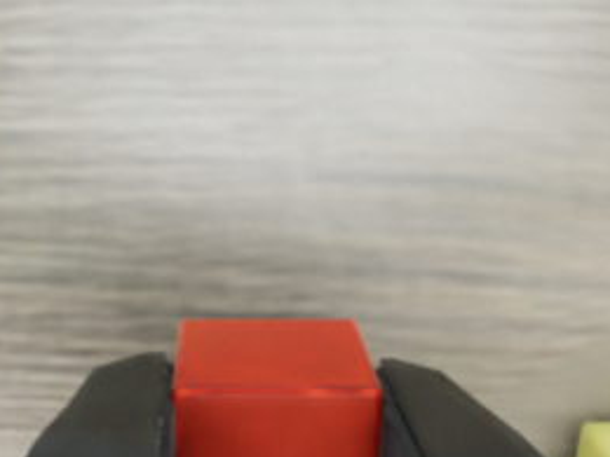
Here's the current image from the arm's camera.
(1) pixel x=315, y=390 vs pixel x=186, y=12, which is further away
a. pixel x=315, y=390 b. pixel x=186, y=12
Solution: b.
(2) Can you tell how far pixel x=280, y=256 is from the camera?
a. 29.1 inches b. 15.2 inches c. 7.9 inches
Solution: c.
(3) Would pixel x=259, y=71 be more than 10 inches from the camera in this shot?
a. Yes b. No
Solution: b.
